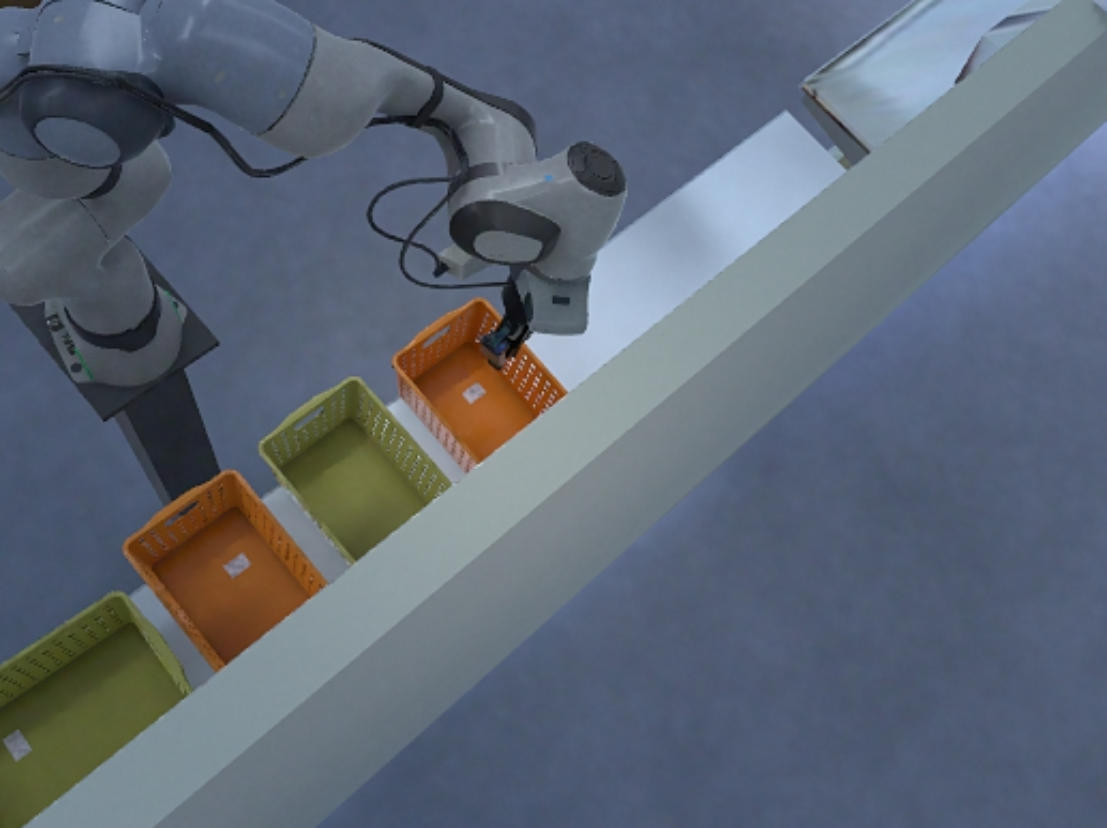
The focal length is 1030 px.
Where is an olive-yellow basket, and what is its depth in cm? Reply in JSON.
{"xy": [328, 491], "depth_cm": 141.7}
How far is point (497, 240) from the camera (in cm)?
104.0
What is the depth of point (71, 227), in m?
1.122
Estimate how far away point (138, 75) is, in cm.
83.8
